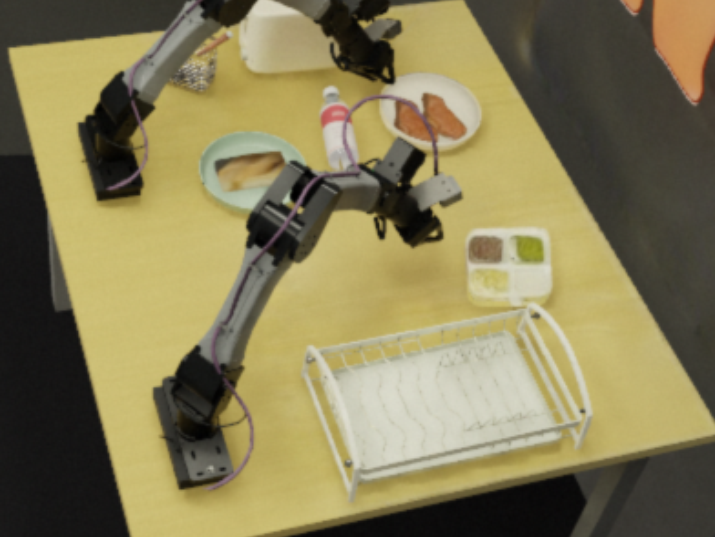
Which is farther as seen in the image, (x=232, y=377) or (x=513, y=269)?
(x=513, y=269)

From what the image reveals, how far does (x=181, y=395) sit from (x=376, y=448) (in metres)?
0.33

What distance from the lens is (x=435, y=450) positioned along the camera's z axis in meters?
2.20

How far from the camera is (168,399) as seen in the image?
2160 mm

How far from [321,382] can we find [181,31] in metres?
0.66

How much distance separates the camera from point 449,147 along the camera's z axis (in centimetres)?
266.3

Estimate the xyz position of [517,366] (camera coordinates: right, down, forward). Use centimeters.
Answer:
(27.6, 16.9, 233.6)

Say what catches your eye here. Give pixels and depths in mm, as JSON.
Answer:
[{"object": "metal wire basket", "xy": [183, 81], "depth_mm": 2678}, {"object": "white divided tray", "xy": [500, 252], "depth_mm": 2504}, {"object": "white dish rack", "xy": [526, 315], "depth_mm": 2341}, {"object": "brown rectangular block", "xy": [248, 181], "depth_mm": 2528}]

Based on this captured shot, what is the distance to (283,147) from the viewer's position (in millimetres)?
2611

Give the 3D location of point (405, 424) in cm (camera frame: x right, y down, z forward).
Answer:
(7.9, 25.6, 222.7)

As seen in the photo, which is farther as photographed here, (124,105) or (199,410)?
(124,105)

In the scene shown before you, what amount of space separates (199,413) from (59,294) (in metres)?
1.22

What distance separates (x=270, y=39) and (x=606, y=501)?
1104mm

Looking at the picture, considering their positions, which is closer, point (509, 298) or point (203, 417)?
point (203, 417)

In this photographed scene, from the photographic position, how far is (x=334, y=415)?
7.258 ft

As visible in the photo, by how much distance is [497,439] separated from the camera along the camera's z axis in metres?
2.16

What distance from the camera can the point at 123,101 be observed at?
239.0 cm

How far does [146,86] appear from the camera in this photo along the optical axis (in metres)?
2.39
